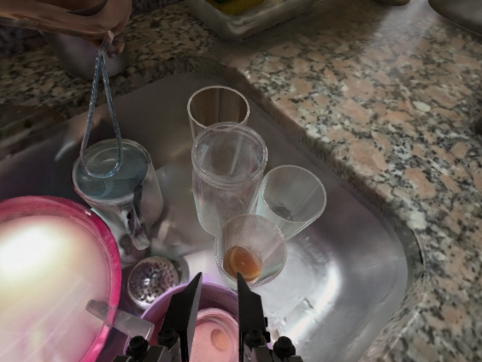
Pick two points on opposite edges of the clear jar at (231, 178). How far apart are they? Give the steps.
True size ≈ 6.4 cm
Opposite edges: (192, 178), (262, 178)
Size in pixels = 262 − 192 = 70 px
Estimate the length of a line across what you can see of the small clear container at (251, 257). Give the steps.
True size ≈ 6.5 cm
Opposite edges: (238, 215), (261, 285)
Size in pixels = √((261 − 238)² + (285 − 215)²) = 74 px
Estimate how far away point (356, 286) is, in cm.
26.6
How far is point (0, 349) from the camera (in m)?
0.201
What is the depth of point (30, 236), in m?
0.245
